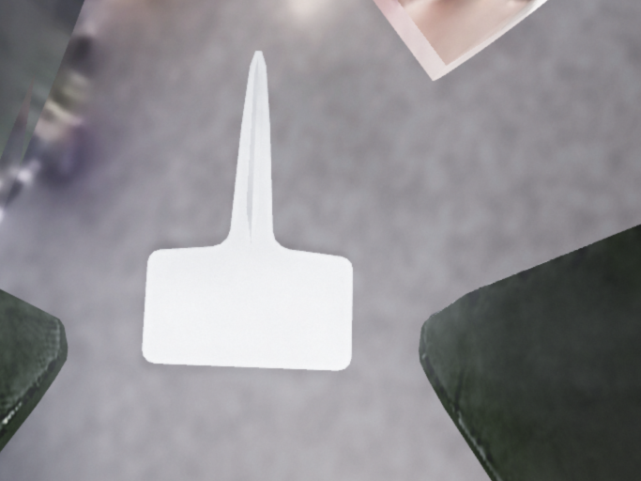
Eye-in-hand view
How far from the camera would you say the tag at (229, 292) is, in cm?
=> 11cm
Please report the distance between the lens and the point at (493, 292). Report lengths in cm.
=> 7cm
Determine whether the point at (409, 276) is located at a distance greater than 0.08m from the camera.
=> yes
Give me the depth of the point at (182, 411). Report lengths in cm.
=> 11cm
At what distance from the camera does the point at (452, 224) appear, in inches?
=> 5in
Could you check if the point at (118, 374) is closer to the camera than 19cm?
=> yes
